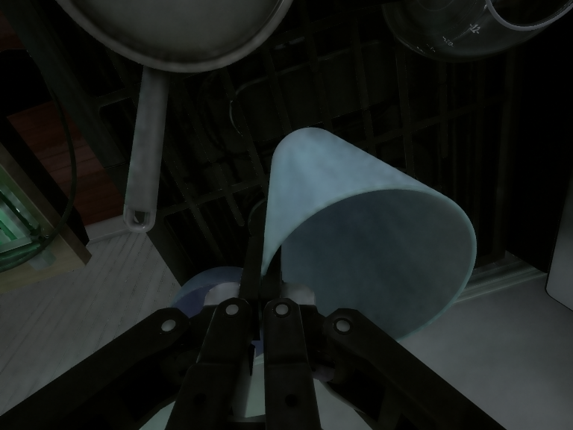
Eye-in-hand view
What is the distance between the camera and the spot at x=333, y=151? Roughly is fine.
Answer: It's roughly 15 centimeters from the lens.
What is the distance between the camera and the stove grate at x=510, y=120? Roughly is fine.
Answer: It's roughly 43 centimeters from the lens.
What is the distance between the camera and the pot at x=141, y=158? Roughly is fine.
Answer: It's roughly 28 centimeters from the lens.
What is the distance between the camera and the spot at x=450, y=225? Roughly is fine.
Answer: It's roughly 13 centimeters from the lens.
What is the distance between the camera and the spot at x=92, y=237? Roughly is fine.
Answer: It's roughly 129 centimeters from the lens.
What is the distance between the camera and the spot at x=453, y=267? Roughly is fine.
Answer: It's roughly 14 centimeters from the lens.
